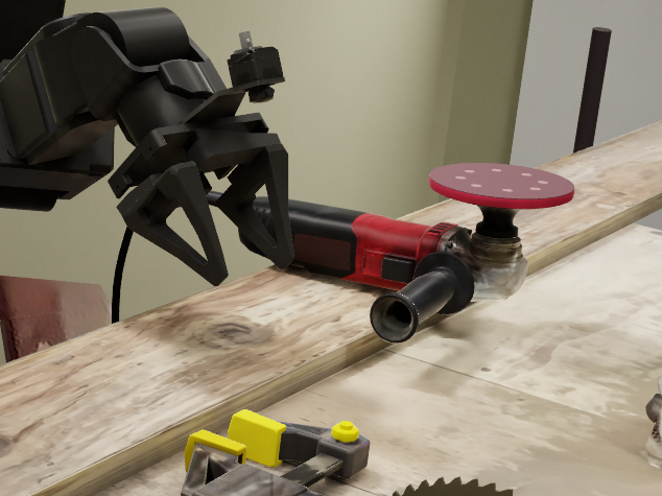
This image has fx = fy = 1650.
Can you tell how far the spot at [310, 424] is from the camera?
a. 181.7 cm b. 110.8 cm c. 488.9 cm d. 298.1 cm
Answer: b
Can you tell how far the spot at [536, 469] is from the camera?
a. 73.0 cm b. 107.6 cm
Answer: b
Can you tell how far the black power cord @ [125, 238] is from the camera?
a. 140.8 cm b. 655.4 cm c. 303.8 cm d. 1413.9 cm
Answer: a
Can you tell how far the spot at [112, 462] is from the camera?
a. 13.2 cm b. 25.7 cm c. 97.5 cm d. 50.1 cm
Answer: c
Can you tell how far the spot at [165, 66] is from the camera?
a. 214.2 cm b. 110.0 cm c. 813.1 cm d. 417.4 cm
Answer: b
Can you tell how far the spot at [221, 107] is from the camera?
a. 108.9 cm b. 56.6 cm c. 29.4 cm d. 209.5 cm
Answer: a
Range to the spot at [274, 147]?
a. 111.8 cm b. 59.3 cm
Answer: a
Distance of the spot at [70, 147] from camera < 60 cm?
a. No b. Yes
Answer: a
